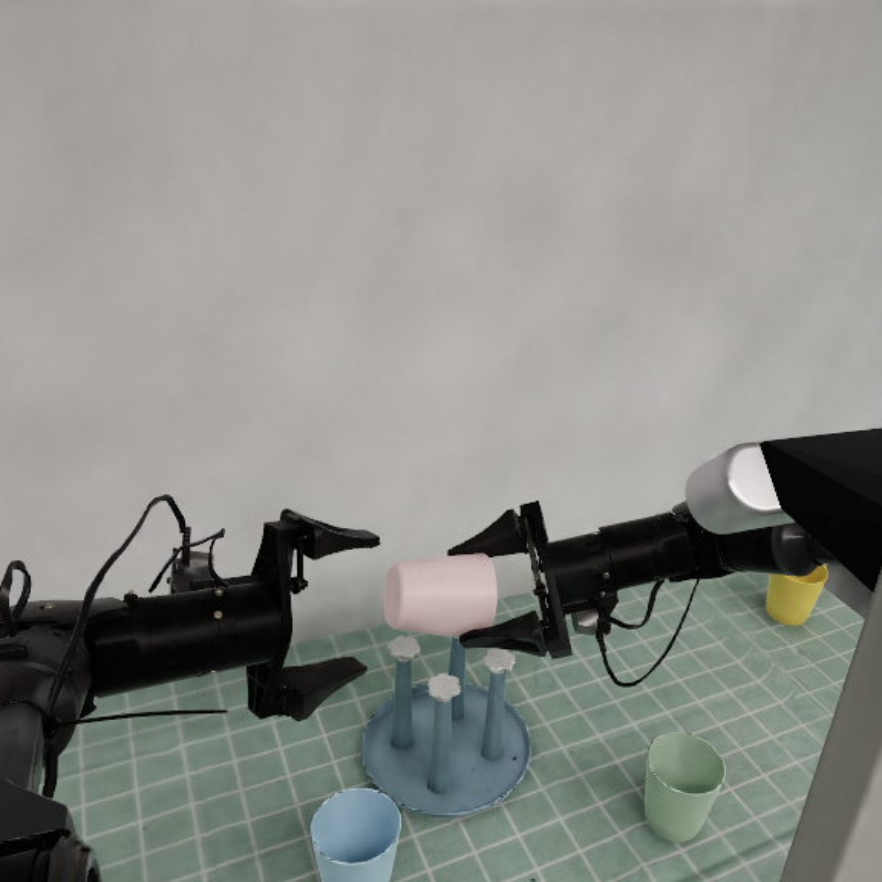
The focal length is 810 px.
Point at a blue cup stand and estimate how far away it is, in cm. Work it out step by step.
Pixel: (427, 737)
Edge pixels: (377, 710), (531, 749)
Size in the image = sqrt((531 - 377)^2 + (749 - 710)^2) = 159 px
Actual size: about 18.0 cm
Depth = focal length * actual size / size in the image = 810 * 18.0 / 159 = 91.7 cm
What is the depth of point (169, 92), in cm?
69.7
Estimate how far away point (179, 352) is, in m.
0.797
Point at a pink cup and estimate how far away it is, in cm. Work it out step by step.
Pixel: (414, 602)
Edge pixels: (384, 602), (497, 592)
Size in the image = sqrt((497 - 384)^2 + (602 - 592)^2) = 113 px
Actual size: about 9.9 cm
Depth = focal length * actual size / size in the image = 810 * 9.9 / 113 = 71.0 cm
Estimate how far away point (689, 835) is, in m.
0.795
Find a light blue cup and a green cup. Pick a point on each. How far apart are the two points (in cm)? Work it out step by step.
Light blue cup: pixel (368, 818), depth: about 74.1 cm
Green cup: pixel (682, 806), depth: about 76.6 cm
Gap in the image plane: about 29.3 cm
Depth gap = 76.6 - 74.1 = 2.5 cm
Total distance = sqrt(gap in the image plane^2 + depth gap^2) = sqrt(29.3^2 + 2.5^2) = 29.4 cm
